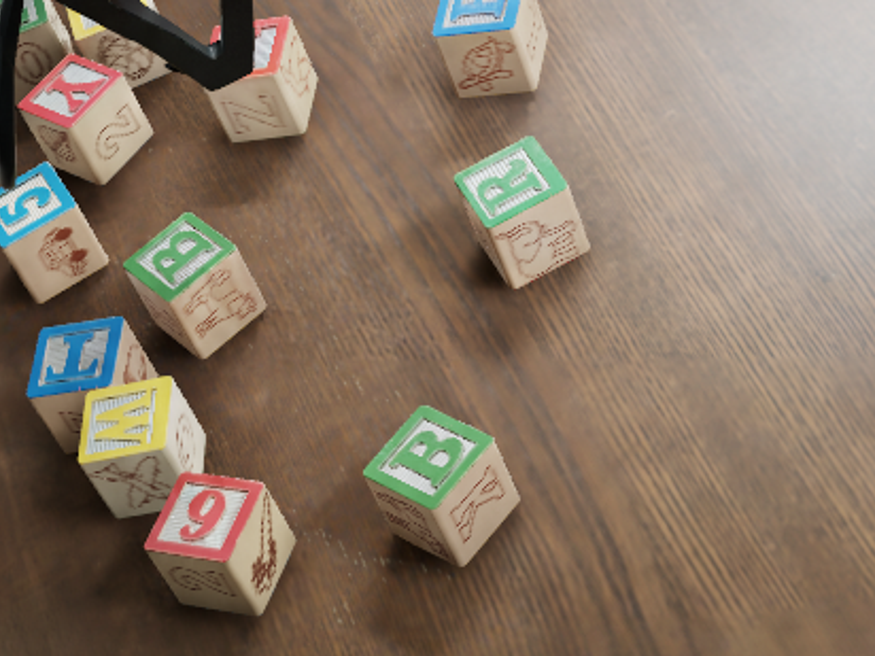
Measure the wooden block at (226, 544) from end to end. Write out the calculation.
True size ≈ 4.2 cm
Opposite edges: (161, 512), (282, 572)
Apparent size = sqrt((282 - 161)^2 + (572 - 512)^2) = 135 px
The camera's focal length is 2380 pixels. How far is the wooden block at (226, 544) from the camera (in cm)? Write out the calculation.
Depth = focal length * true size / apparent size = 2380 * 4.2 / 135 = 74.0 cm
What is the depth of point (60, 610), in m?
0.748
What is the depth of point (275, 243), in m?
0.822
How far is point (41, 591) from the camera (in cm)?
75.5
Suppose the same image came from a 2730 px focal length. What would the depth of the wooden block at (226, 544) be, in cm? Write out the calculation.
Depth = focal length * true size / apparent size = 2730 * 4.2 / 135 = 84.9 cm
